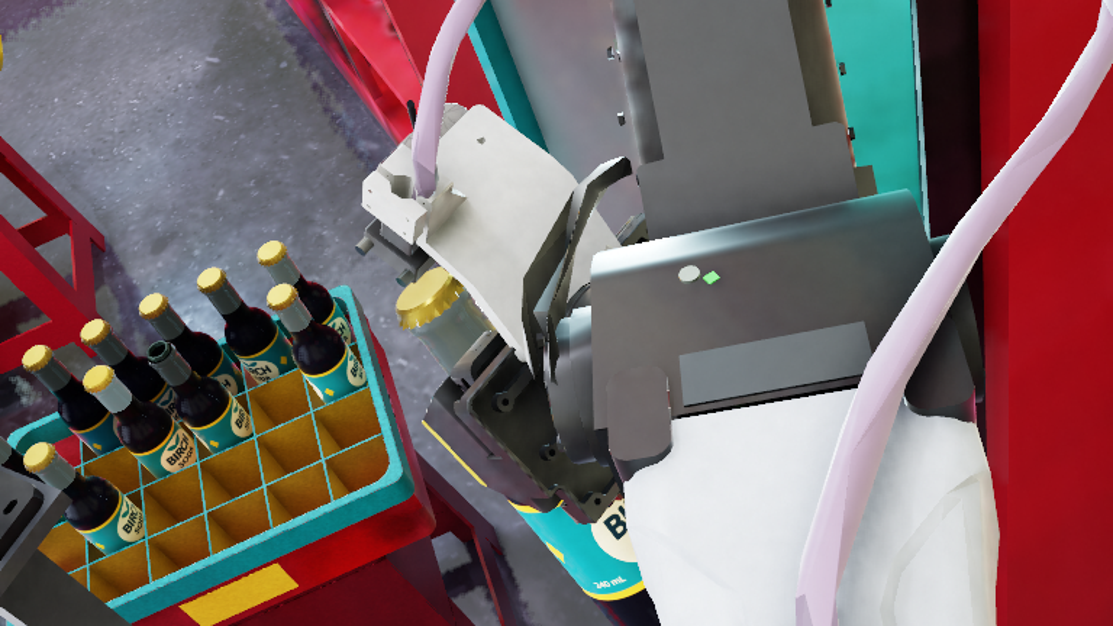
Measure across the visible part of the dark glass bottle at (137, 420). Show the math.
True size ≈ 4.8 cm
Endpoints: (120, 438), (156, 402)
Size in pixels = √((156 − 120)² + (438 − 402)²) = 51 px
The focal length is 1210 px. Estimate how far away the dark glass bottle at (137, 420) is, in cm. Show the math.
Depth = focal length × true size ÷ size in pixels = 1210 × 4.8 ÷ 51 = 113.9 cm
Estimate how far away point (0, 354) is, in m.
2.14
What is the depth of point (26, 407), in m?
2.17
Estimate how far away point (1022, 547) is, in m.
0.75
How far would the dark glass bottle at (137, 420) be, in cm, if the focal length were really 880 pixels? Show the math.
Depth = focal length × true size ÷ size in pixels = 880 × 4.8 ÷ 51 = 82.8 cm
